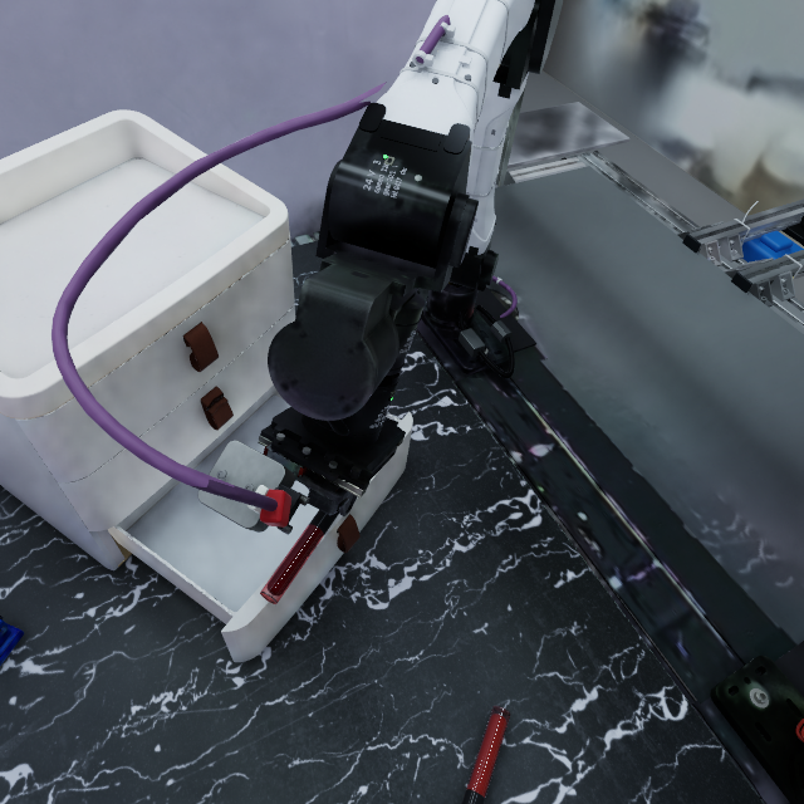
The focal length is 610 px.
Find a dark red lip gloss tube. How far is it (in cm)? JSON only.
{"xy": [284, 581], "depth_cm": 46.6}
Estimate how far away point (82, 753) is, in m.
0.474
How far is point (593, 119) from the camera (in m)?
1.243
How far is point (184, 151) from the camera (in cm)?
53.8
